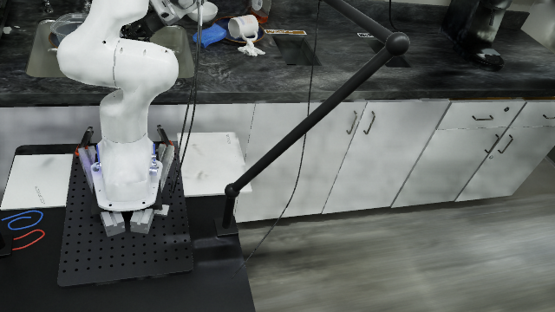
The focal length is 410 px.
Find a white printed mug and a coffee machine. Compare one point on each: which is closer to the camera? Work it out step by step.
White printed mug: at (243, 24), depth ≈ 162.4 cm
Coffee machine: at (473, 21), depth ≈ 193.5 cm
Depths: 162.4 < 193.5
Answer: white printed mug
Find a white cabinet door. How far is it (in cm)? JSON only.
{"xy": [429, 185], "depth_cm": 216.9}
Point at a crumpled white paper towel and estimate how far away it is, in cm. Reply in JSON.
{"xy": [246, 49], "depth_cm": 159.6}
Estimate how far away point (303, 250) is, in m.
2.040
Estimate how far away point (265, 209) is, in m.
1.943
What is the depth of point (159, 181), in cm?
113.1
